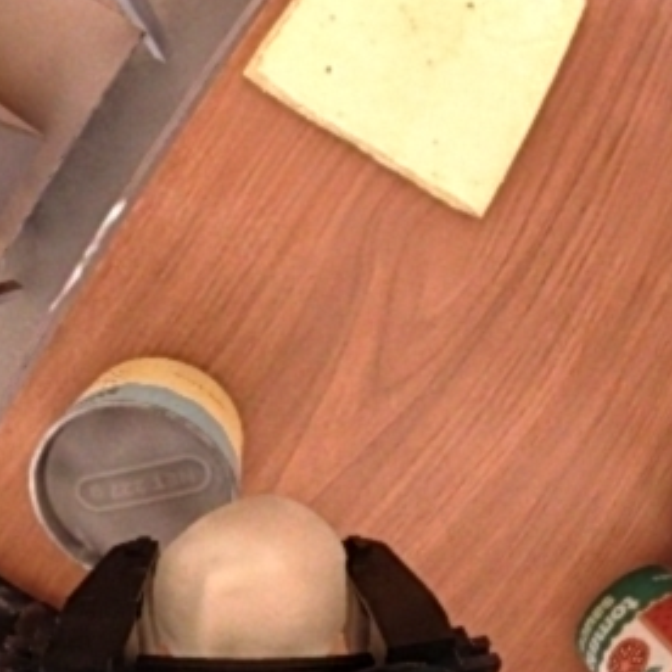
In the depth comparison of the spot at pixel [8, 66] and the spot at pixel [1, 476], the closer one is the spot at pixel [1, 476].
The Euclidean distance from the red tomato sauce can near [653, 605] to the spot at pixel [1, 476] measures 299 millimetres.
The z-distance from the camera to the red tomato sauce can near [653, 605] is 248 millimetres.
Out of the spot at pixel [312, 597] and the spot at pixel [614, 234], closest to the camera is the spot at pixel [312, 597].
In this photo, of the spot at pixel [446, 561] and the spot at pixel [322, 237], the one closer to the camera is the spot at pixel [322, 237].
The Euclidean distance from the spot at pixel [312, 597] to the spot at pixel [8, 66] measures 795 millimetres.
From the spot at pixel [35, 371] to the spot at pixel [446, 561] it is 192 millimetres.
